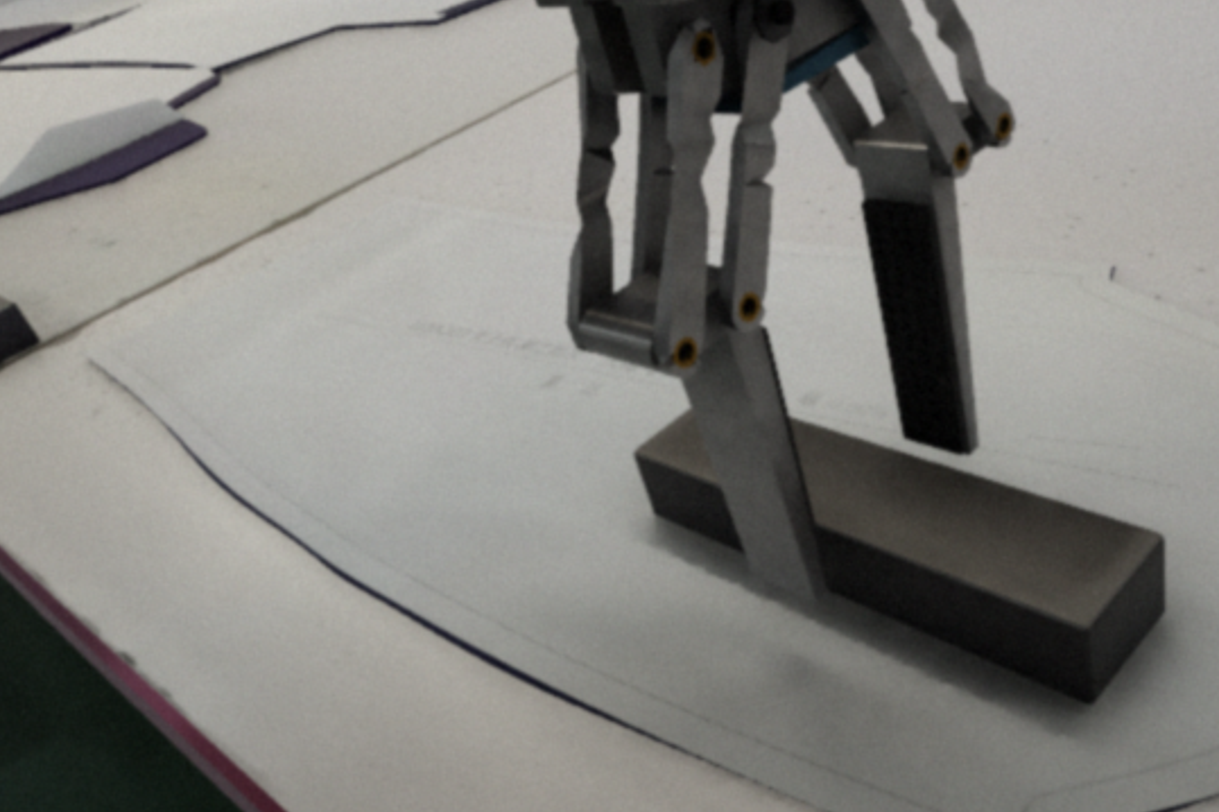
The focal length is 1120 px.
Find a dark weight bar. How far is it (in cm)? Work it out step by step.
Location: (1018, 564)
Edges: (938, 637), (987, 479)
Span in the image = sqrt((987 - 938)**2 + (637 - 479)**2) = 165 px
Actual span ~ 4.2 cm
Depth = focal length * actual span / span in the image = 1120 * 4.2 / 165 = 28.5 cm
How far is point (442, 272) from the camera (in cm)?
56.3
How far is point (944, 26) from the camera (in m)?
0.249
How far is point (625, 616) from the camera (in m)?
0.318
